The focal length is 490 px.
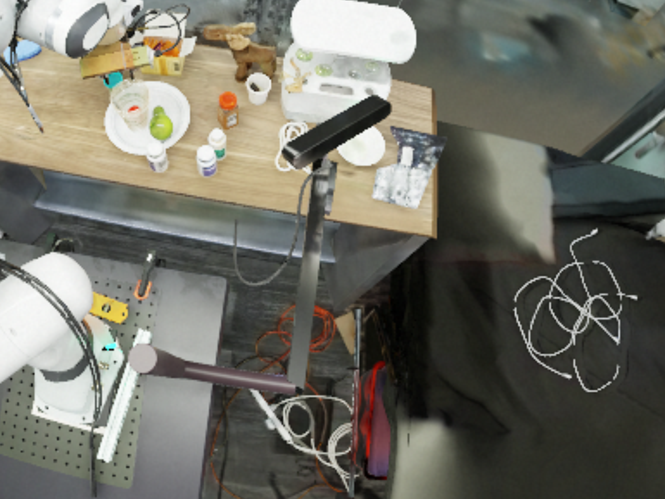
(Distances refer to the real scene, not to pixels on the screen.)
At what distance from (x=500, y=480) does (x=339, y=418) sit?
925 mm

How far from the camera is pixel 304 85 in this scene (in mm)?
1071

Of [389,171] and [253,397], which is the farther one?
[253,397]

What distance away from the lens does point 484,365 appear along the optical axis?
1322mm

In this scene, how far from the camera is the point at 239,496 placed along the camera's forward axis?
1858 millimetres

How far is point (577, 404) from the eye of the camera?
1.34 meters

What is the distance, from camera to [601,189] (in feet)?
5.27

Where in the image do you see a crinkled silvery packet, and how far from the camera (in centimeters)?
(408, 185), 119.5 centimeters

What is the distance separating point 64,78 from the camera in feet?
3.65

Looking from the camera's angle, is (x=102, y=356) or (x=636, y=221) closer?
(x=102, y=356)

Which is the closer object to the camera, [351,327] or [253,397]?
[253,397]

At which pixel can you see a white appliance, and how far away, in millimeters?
(365,38), 939 millimeters

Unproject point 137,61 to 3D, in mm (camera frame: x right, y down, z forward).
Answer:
(-357, -342, 792)

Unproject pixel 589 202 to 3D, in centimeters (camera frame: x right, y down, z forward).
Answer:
(92.5, -14.2, 157.1)

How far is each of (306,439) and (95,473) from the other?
126.5 centimetres

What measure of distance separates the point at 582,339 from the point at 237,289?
1.42m

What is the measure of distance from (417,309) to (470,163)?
1.695 ft

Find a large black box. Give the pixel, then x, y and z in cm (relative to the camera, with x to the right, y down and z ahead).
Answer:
(543, 465), at (63.1, 65.1, 126.5)

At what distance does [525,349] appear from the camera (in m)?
1.36

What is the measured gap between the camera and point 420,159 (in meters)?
1.23
